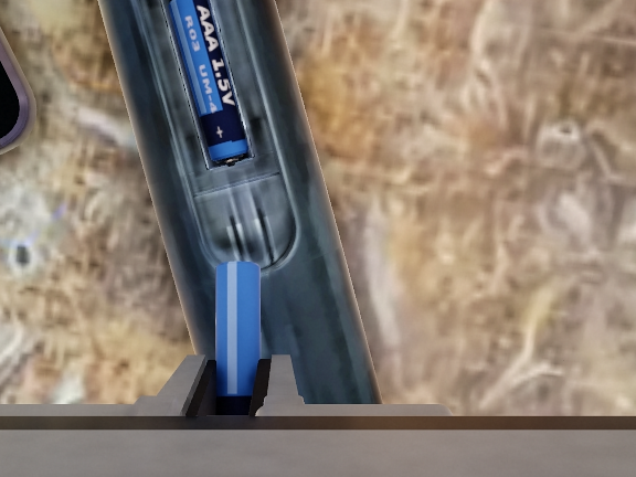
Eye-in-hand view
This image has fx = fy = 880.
The camera sees the blue battery at <203, 57> at a depth of 221 millimeters.
Measured point to point, pixel <554, 446> and the blue battery at <203, 57> are 152 millimeters apart.
In this image, the depth of pixel <8, 374> is roughly 245 millimeters.
